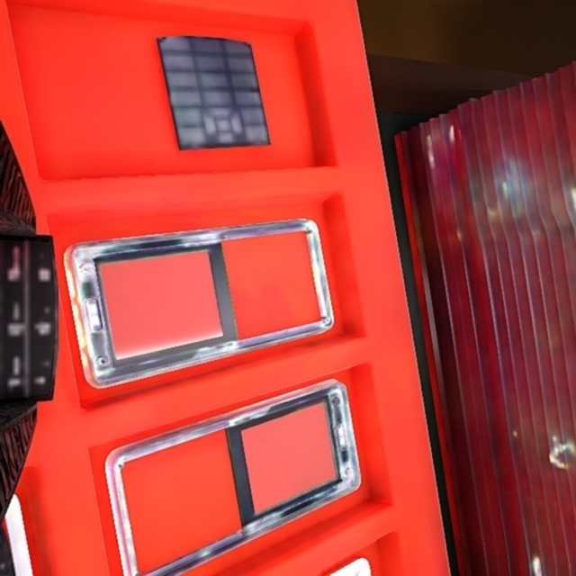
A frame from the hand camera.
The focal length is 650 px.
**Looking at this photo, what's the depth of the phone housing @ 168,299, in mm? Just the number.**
274

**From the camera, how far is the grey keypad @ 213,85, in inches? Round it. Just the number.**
12

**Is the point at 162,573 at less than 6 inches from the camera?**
no

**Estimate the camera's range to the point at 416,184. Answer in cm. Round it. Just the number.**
38

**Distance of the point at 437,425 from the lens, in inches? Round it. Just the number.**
15

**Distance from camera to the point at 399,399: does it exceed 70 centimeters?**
no

